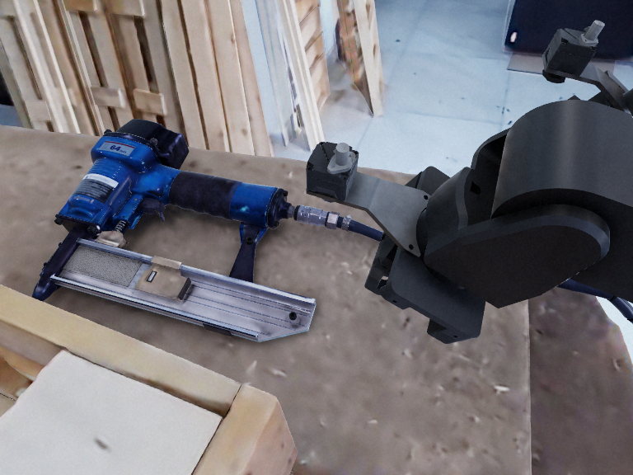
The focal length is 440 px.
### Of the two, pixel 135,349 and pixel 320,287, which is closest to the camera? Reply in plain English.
Between pixel 135,349 and pixel 320,287, the one that comes first in depth is pixel 135,349.

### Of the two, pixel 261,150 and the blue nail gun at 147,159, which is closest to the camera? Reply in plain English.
Between pixel 261,150 and the blue nail gun at 147,159, the one that comes first in depth is the blue nail gun at 147,159.

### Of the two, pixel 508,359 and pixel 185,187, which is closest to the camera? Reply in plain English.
Between pixel 508,359 and pixel 185,187, the one that comes first in depth is pixel 508,359.

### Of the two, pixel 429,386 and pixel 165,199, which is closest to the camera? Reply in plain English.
Between pixel 429,386 and pixel 165,199, the one that comes first in depth is pixel 429,386.

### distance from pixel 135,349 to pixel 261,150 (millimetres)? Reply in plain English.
Straight-line distance, pixel 135,349 to pixel 261,150: 1839 mm.

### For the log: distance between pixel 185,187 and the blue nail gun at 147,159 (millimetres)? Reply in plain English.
The straight-line distance between pixel 185,187 and the blue nail gun at 147,159 is 69 mm.

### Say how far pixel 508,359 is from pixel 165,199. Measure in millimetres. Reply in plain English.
The direct distance between pixel 508,359 and pixel 165,199 works out to 442 mm.

